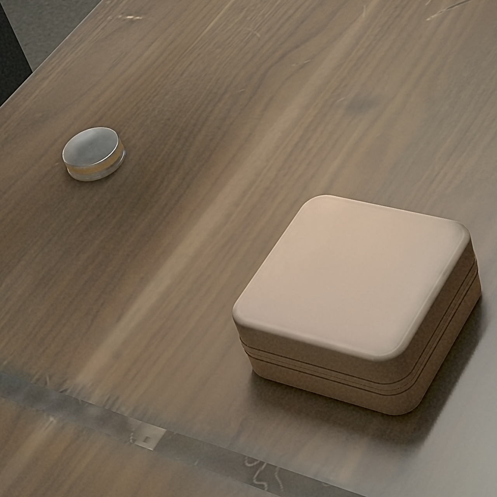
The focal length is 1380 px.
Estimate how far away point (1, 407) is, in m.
0.770
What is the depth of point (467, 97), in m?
0.853
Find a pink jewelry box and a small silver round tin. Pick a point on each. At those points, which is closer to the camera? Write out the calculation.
Pink jewelry box: pixel (325, 301), depth: about 69.8 cm
Small silver round tin: pixel (96, 162), depth: about 88.3 cm
Depths: 69.8 < 88.3
Closer to the camera: pink jewelry box
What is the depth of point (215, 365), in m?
0.750
